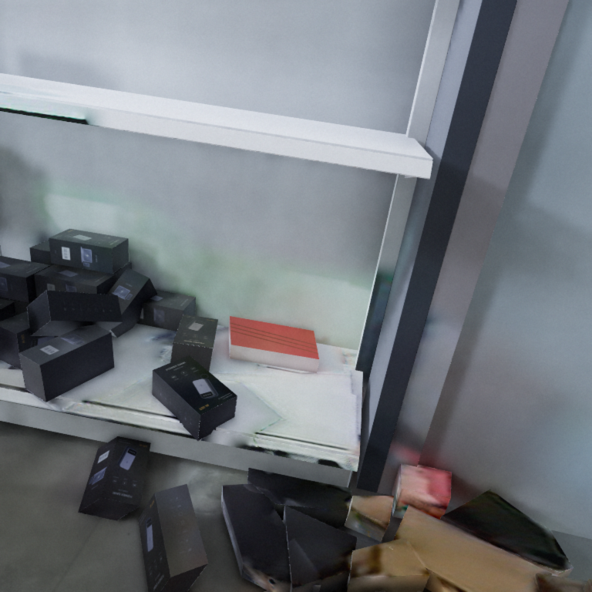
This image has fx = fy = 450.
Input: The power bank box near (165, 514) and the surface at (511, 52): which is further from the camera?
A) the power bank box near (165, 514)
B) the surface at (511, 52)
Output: A
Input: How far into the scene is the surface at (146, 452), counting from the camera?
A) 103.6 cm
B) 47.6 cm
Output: A
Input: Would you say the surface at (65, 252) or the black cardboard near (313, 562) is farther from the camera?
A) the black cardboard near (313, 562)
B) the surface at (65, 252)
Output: B
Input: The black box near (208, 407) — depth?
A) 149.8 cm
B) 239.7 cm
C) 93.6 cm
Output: C
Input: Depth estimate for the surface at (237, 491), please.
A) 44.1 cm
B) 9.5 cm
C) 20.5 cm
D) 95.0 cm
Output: D
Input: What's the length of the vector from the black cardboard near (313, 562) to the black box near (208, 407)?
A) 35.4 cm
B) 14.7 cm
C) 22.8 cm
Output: A
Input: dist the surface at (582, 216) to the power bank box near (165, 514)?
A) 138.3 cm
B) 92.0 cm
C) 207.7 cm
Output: B
